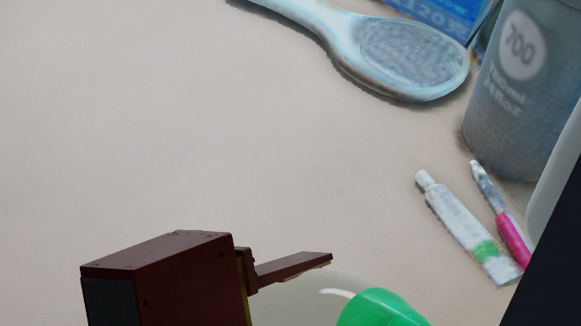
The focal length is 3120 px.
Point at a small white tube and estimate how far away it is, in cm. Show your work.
Pixel: (468, 229)
Opposite edges: (417, 173), (510, 280)
Size in the image = sqrt((510 - 417)**2 + (280 - 173)**2) = 142 px
True size ~ 9.5 cm
Distance from the camera = focal length * true size / size in the image = 3120 * 9.5 / 142 = 208.7 cm
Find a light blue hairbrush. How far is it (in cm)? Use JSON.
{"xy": [393, 56], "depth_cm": 205.5}
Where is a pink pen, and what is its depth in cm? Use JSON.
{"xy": [521, 257], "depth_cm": 197.6}
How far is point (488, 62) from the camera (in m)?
1.996
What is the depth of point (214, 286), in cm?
164.2
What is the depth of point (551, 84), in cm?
196.1
